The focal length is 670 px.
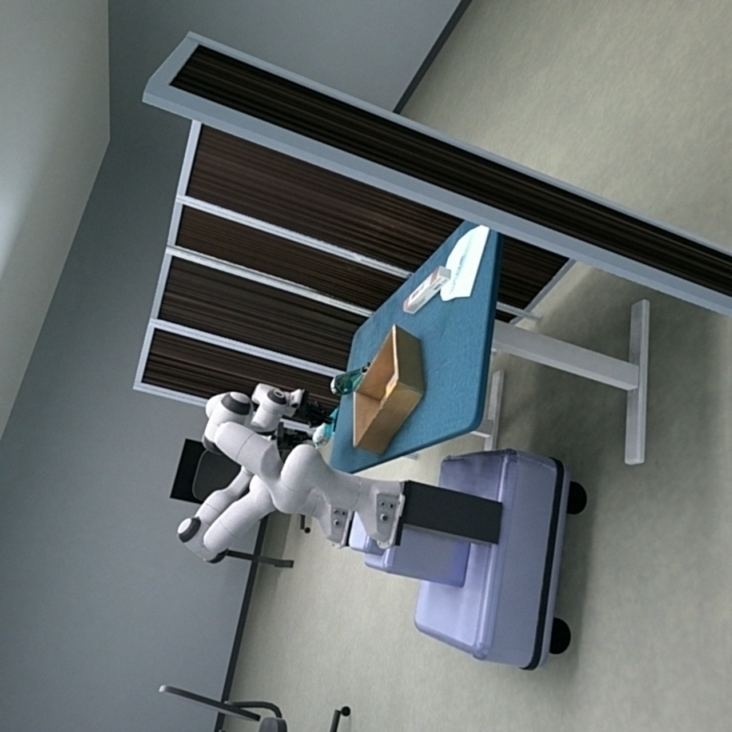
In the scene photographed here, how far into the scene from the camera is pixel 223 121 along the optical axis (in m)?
1.14

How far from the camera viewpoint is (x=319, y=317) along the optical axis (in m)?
3.32

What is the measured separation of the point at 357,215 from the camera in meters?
2.70

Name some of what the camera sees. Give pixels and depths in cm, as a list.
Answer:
- flat white bag (461,281): 218.7 cm
- green spray bottle (339,387): 304.5 cm
- cardboard box (397,355): 227.4 cm

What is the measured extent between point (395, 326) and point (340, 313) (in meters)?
0.94

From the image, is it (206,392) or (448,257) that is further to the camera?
(206,392)

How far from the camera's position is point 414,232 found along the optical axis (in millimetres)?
2753

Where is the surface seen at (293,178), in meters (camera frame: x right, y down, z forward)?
(-0.280, -0.721, 2.567)

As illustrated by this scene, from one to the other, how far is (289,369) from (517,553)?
1.73 metres

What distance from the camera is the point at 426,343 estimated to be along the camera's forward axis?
235.4 cm

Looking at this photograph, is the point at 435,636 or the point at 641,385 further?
the point at 435,636

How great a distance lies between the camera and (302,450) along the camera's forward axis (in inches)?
80.49

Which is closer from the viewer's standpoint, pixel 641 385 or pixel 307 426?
pixel 641 385

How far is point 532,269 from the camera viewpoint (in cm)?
288.7

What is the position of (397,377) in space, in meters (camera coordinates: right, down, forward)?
(0.103, 0.037, 2.204)

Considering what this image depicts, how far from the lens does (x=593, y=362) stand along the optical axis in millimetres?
2265

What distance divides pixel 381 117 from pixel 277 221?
1225mm

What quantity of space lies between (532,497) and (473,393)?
0.64 meters
